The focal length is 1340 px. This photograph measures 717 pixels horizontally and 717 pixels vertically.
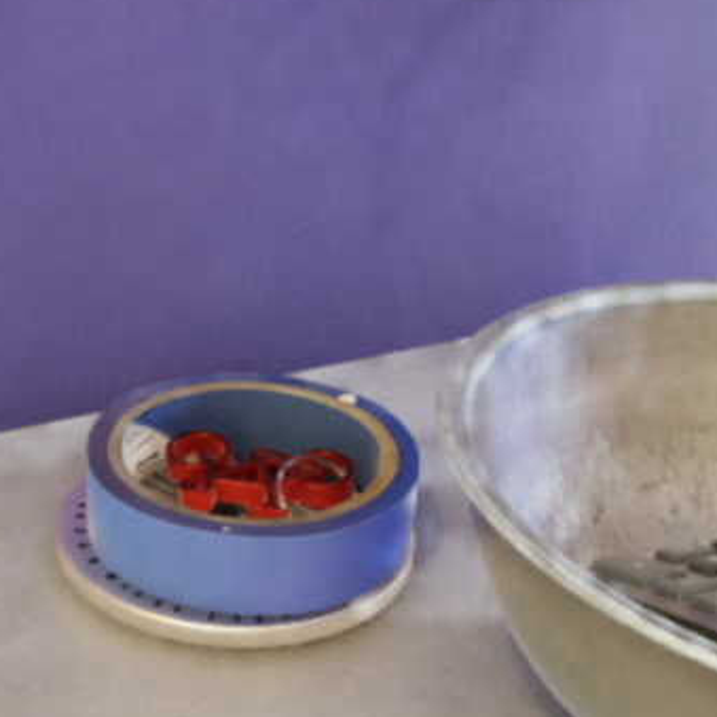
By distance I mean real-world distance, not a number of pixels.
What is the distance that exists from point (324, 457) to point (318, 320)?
152 millimetres

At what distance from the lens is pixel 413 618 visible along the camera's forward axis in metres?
0.362

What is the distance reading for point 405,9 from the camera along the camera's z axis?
49.9 cm

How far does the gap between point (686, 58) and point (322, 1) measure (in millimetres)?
189

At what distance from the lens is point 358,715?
0.323 metres

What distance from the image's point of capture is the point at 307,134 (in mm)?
496

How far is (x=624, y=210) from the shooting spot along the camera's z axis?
2.002 feet

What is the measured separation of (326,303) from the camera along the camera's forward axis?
0.533 m

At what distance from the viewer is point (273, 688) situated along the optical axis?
32.9 cm

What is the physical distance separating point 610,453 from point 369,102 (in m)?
0.183

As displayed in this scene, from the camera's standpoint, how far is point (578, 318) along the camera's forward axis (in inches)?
14.62

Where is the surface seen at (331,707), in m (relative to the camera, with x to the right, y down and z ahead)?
(-0.007, 0.086, 0.325)

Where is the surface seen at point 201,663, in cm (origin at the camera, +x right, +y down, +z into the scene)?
(-4.0, 7.8, 33.6)

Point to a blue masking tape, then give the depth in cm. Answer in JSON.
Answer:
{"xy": [132, 432], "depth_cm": 38.3}
